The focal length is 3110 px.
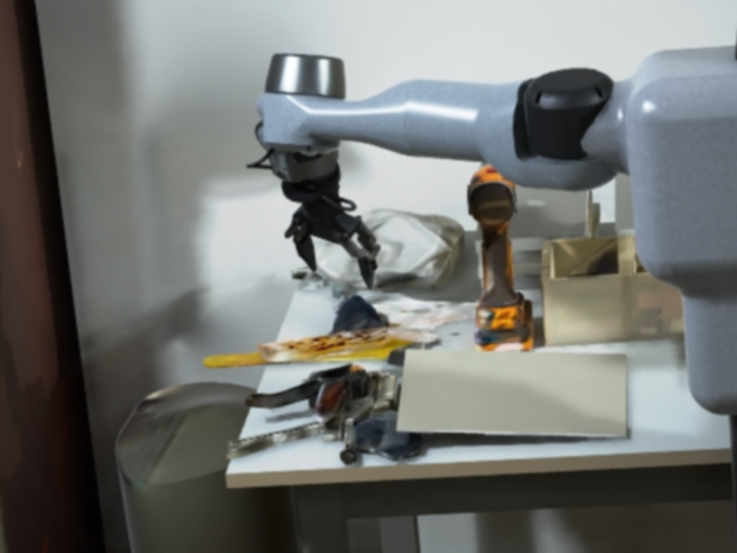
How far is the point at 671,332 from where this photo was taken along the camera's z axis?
3.947 m

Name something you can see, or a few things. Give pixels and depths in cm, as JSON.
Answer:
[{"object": "orange power drill", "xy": [506, 326], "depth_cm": 394.5}, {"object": "dark blue cloth", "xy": [403, 445], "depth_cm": 364.0}]

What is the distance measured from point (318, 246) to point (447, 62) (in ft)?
1.180

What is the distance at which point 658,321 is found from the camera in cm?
394.4

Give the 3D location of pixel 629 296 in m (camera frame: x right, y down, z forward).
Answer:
(0.331, 0.025, 3.937)

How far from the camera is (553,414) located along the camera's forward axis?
3.693m

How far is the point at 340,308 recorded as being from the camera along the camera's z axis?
13.432ft

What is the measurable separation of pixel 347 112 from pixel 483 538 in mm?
1450

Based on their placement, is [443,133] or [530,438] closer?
[443,133]

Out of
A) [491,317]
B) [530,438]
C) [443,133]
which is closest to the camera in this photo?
[443,133]

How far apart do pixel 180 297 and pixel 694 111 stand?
5.282ft

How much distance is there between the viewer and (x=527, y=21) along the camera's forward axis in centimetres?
452.3

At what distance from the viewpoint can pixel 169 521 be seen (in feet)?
14.327

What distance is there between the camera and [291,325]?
4.148 meters

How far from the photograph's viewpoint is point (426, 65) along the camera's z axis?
455.9cm

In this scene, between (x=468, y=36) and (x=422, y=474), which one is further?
(x=468, y=36)

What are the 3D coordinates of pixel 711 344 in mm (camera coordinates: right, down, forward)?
(369, 74, 3346)

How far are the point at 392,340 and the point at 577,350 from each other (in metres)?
0.242
